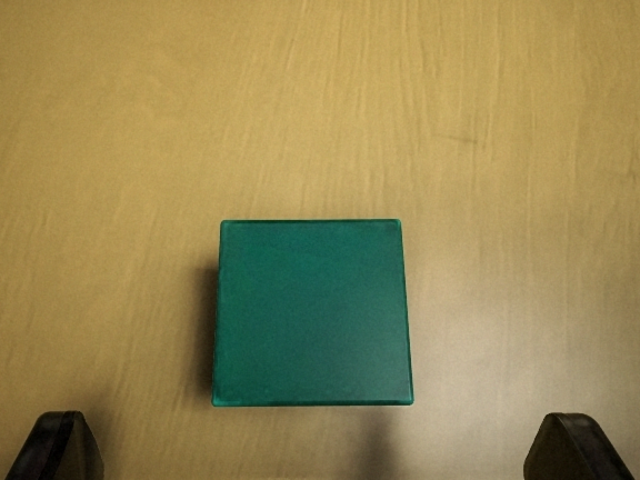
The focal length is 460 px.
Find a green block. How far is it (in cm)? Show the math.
Location: (296, 329)
Edge pixels: (215, 312), (407, 312)
Apparent size = 407 − 215 = 192 px
Actual size ≈ 5.0 cm
Depth = focal length × actual size ÷ apparent size = 460 × 5.0 ÷ 192 = 12.0 cm
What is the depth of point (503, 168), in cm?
18.7
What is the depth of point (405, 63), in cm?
20.3
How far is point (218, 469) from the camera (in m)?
0.153
